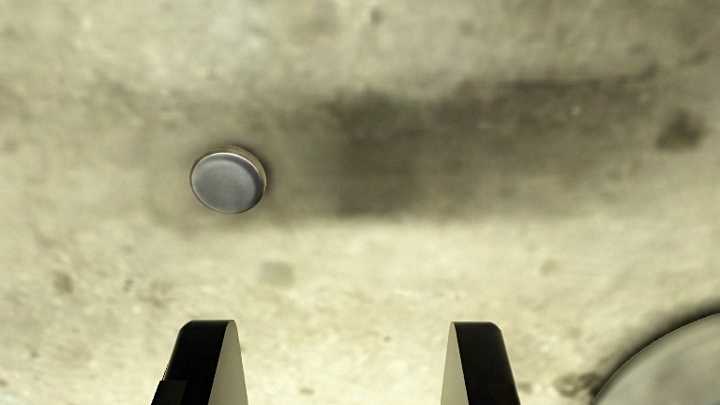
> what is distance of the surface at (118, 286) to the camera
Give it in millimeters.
about 149 mm
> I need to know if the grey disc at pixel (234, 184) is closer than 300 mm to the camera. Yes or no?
yes
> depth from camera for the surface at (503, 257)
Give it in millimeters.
about 146 mm
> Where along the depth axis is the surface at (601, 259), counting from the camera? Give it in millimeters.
about 147 mm
